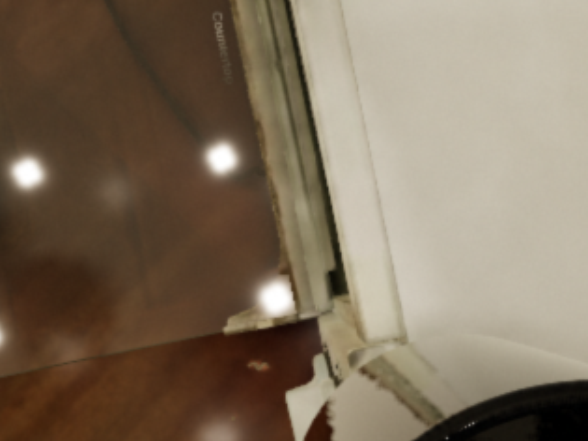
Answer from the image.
**Question:** Where along the depth axis is point x=36, y=397, counting from the camera (centimeters)? Use a full sentence.
**Answer:** The range from the camera to point x=36, y=397 is 46.3 cm.

**Question:** For point x=434, y=354 and point x=422, y=277, whose distance to the camera is larger? Use a full sentence.
**Answer:** Comparing point x=434, y=354 with point x=422, y=277, the object at greater depth is point x=422, y=277.

**Question:** quick check: point x=443, y=346 or point x=112, y=395 closer to cam? Use a full sentence.
**Answer:** For point x=443, y=346 versus point x=112, y=395, closer to the camera is point x=443, y=346.

**Question:** what is distance of point x=157, y=406 to the camera
I need it in centimeters. Use a full sentence.
**Answer:** In camera coordinates, point x=157, y=406 has a depth of 46.3 cm.

**Question:** How far away does point x=114, y=376 sit from the point where this was shot (centimeters)? Use a full sentence.
**Answer:** The z-distance from the camera to point x=114, y=376 is 46.4 cm.

**Question:** Not the pixel distance, the real one: how far is point x=112, y=395 from point x=443, y=346 (centimeters)? Use a full sentence.
**Answer:** Taking depth into account, point x=112, y=395 and point x=443, y=346 are 30.9 cm apart.

**Question:** How far is point x=434, y=354 located from point x=36, y=397 (centimeters)? Use a full sentence.
**Answer:** In the real scene, point x=434, y=354 and point x=36, y=397 are separated by 33.3 cm, point to point.

